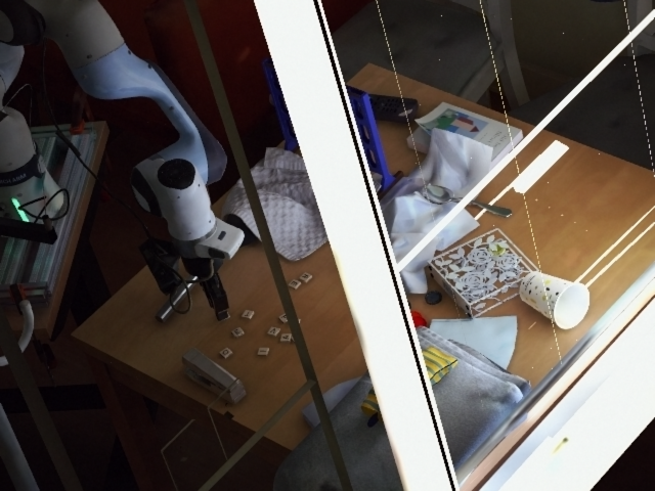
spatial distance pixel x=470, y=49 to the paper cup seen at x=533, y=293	1.17 m
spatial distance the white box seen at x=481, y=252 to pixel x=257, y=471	1.02 m
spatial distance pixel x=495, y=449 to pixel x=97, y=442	1.51 m
